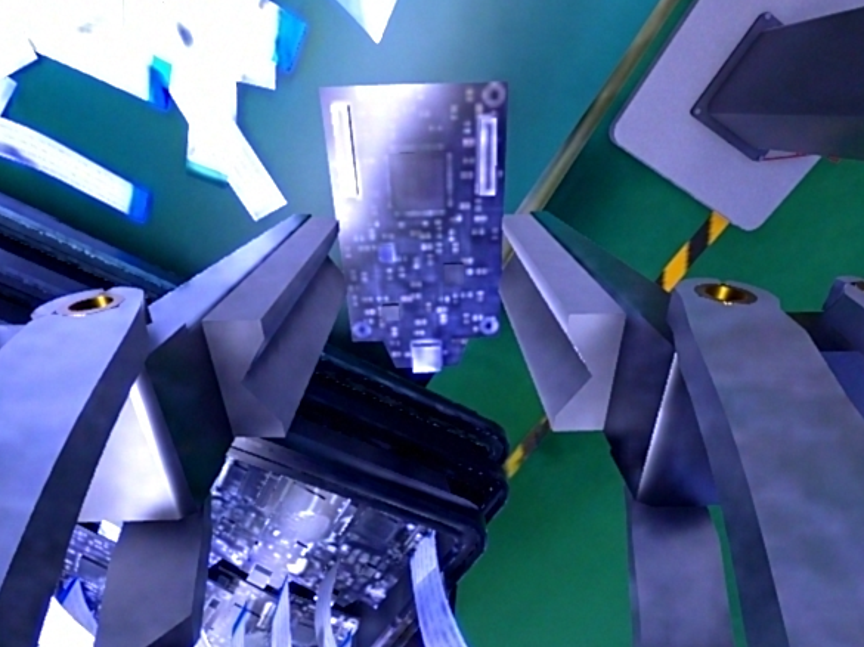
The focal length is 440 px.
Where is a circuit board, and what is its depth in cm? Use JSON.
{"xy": [430, 275], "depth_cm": 11.5}
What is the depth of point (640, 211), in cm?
103.5
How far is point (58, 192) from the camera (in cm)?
19.0
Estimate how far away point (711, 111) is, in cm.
87.5
